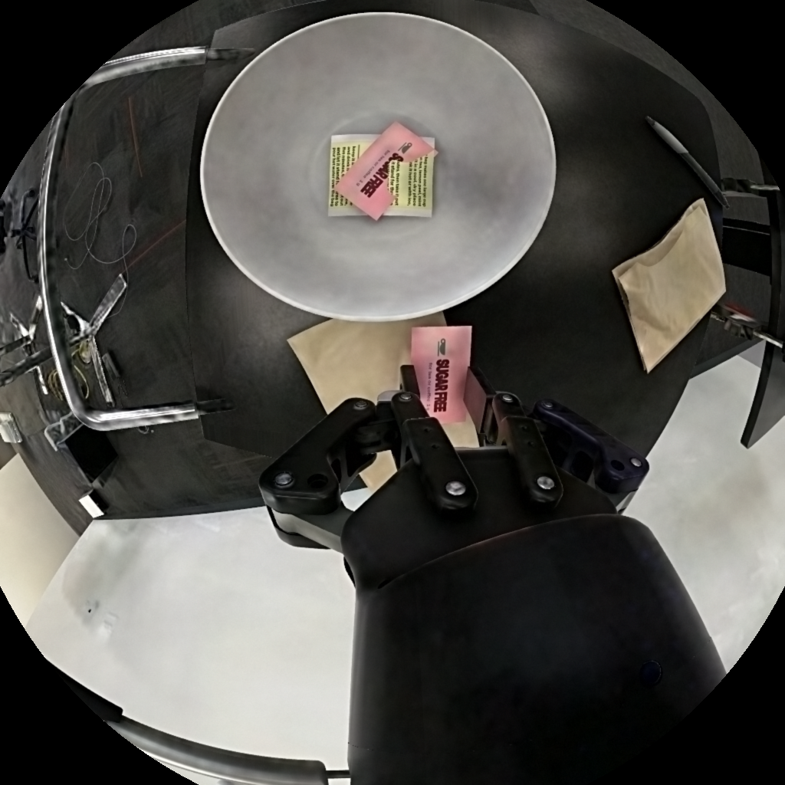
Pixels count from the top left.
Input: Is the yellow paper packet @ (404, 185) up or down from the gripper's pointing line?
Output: up
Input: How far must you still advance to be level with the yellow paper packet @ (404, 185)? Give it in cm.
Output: 3.7 centimeters
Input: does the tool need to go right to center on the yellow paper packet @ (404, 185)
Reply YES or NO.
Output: NO
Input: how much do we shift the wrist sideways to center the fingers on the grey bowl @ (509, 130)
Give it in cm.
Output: 3.7 centimeters right
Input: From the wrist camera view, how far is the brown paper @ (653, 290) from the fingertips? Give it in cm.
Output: 21.3 centimeters
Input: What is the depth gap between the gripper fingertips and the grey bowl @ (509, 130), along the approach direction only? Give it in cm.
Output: 1.0 centimeters
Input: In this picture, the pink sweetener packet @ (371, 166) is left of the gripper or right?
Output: left
